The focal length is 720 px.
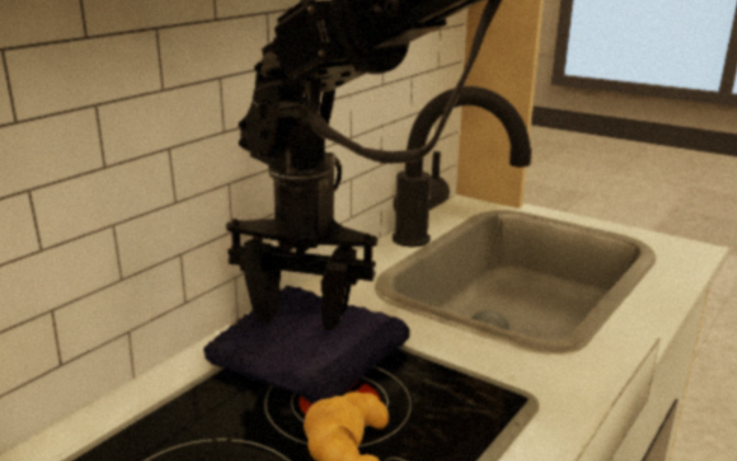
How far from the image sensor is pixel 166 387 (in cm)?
46.5

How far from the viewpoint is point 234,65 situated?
0.487 m

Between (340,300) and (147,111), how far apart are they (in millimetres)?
168

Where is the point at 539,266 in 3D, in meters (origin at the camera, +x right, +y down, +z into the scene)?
(0.176, 0.037, 0.754)

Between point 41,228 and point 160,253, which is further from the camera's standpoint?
point 160,253

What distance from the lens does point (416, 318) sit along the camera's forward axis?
0.555 meters

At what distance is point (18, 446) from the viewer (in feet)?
1.339

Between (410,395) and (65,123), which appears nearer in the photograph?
(65,123)

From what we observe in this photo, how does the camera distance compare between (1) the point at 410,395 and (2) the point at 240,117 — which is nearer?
(1) the point at 410,395

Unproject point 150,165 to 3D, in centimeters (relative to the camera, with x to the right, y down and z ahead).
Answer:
(-13.6, -4.0, 44.6)

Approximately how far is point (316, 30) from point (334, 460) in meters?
0.220

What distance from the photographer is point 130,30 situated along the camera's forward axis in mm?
412

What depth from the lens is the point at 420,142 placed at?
64.9cm

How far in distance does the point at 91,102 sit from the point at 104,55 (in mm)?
27

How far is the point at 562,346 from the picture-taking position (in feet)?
1.677

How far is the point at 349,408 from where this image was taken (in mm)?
408

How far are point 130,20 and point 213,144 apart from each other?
0.103m

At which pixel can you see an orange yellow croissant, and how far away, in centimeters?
(337, 420), 39.6 centimeters
